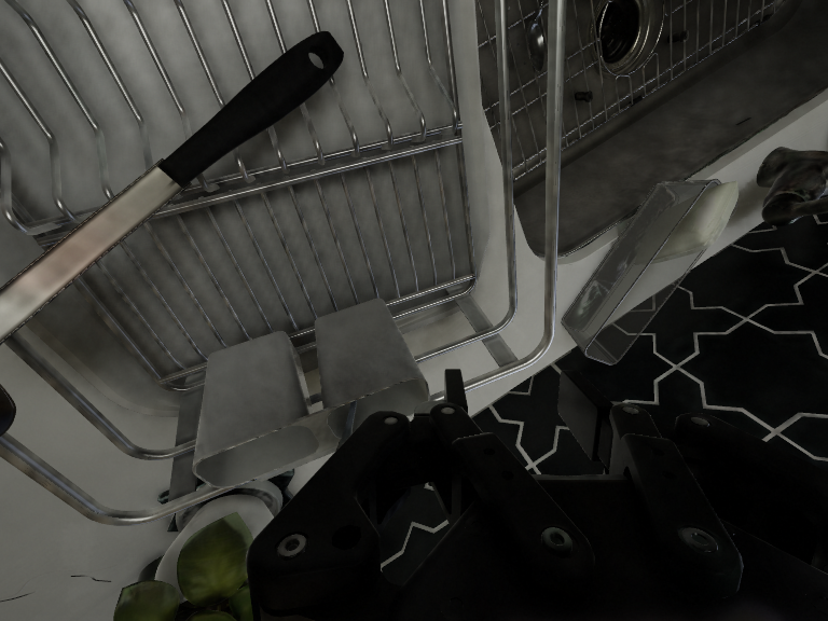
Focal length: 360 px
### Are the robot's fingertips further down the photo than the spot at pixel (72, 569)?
no

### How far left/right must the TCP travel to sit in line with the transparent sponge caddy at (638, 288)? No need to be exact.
right: 23cm

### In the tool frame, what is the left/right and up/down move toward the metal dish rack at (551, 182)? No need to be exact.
right: 4cm, then up: 10cm

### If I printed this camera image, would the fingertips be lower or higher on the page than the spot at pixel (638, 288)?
lower

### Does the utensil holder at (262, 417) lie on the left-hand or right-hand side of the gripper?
left

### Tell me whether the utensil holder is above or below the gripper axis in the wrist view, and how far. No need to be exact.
down: 5cm

